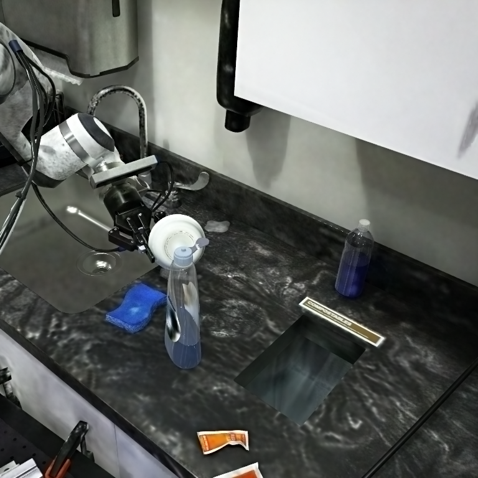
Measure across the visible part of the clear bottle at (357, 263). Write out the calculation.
True size ≈ 5.8 cm
Edge pixels: (340, 259), (368, 266)
Size in pixels = √((368 − 340)² + (266 − 259)²) = 29 px
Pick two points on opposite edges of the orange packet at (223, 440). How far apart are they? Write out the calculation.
True size ≈ 7.7 cm
Edge pixels: (200, 443), (248, 438)
Size in pixels = √((248 − 200)² + (443 − 438)²) = 48 px
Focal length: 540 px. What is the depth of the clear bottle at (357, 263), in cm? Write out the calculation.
Distance = focal length × true size / size in pixels = 540 × 5.8 / 29 = 108.0 cm
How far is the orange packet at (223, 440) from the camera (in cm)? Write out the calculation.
Distance = focal length × true size / size in pixels = 540 × 7.7 / 48 = 86.6 cm
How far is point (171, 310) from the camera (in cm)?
92.7
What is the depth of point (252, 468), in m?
0.813
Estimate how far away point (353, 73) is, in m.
0.686
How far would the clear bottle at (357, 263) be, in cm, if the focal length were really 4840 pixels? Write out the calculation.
Distance = focal length × true size / size in pixels = 4840 × 5.8 / 29 = 968.0 cm
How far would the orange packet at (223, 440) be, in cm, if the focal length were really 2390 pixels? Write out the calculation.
Distance = focal length × true size / size in pixels = 2390 × 7.7 / 48 = 383.4 cm
